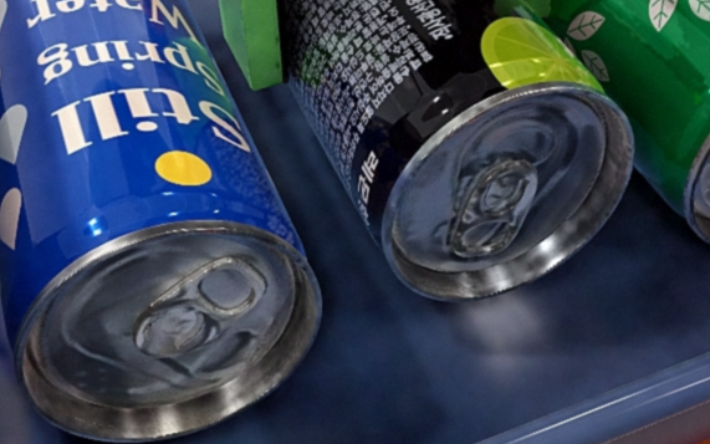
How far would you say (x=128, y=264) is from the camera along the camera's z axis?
0.157 meters

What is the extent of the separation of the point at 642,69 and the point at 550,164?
0.032m

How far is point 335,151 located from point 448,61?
3.2 cm

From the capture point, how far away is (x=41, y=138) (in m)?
0.171

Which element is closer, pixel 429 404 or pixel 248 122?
pixel 429 404

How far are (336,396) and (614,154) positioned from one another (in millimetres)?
72

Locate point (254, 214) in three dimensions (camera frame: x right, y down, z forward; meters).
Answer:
(-0.017, -0.001, 0.163)

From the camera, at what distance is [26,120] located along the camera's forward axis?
0.176 meters

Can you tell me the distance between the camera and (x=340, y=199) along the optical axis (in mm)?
226

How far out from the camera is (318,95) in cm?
19.8

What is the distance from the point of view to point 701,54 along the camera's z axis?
0.190 metres

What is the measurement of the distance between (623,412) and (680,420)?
0.010 m

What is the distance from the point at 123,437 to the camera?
179 mm

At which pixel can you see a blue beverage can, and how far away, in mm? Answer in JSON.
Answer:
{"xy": [112, 297], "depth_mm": 161}

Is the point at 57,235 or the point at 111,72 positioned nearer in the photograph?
the point at 57,235

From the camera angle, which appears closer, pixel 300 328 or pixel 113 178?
pixel 113 178

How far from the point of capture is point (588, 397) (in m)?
0.189

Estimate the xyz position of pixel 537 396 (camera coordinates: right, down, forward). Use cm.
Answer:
(3.6, 3.4, 18.9)
